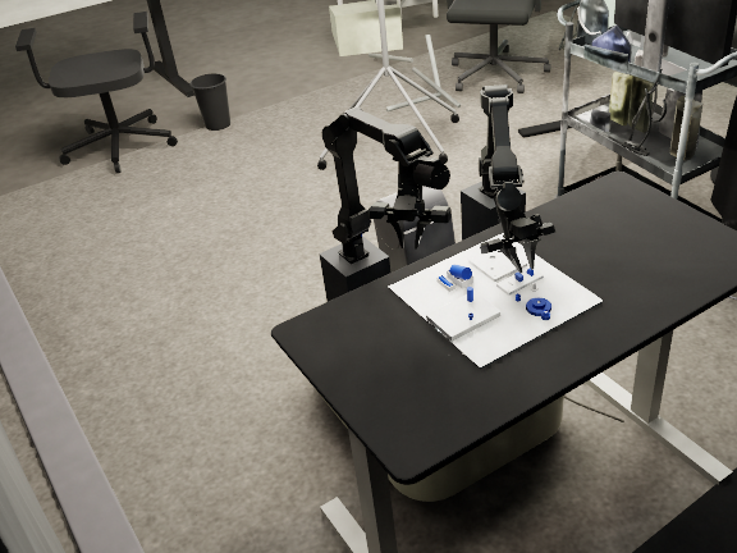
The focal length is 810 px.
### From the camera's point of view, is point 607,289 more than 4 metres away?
no

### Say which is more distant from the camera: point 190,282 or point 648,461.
point 190,282

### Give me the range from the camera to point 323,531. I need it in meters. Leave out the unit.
2.47

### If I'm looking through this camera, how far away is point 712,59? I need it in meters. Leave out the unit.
2.72

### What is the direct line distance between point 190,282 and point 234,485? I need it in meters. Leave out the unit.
1.19

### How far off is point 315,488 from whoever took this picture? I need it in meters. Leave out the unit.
2.61

